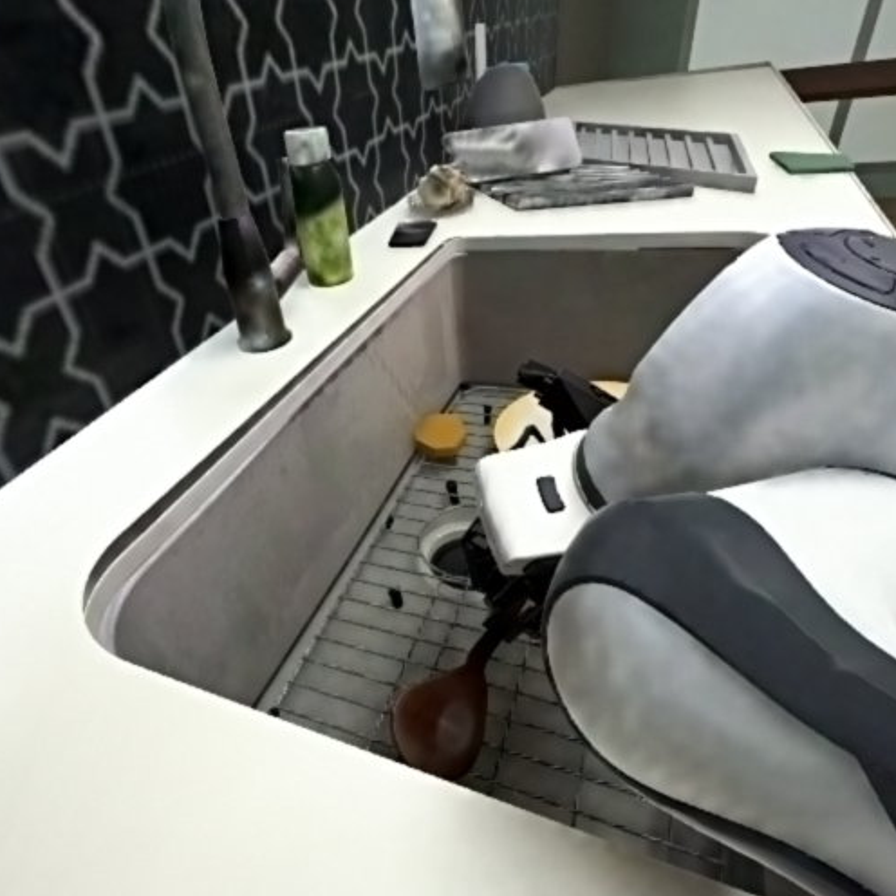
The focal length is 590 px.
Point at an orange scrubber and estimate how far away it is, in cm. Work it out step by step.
Location: (450, 434)
Edges: (415, 435), (466, 435)
Span in the image = 466 - 415 = 51 px
True span: about 6.7 cm
Depth = focal length * true span / span in the image = 590 * 6.7 / 51 = 77.5 cm
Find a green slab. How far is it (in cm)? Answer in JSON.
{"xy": [828, 163], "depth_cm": 85.2}
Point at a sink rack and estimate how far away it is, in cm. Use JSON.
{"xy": [277, 707], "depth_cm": 51.7}
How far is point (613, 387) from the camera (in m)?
0.83
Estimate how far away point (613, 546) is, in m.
0.18
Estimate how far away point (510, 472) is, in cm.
31.2
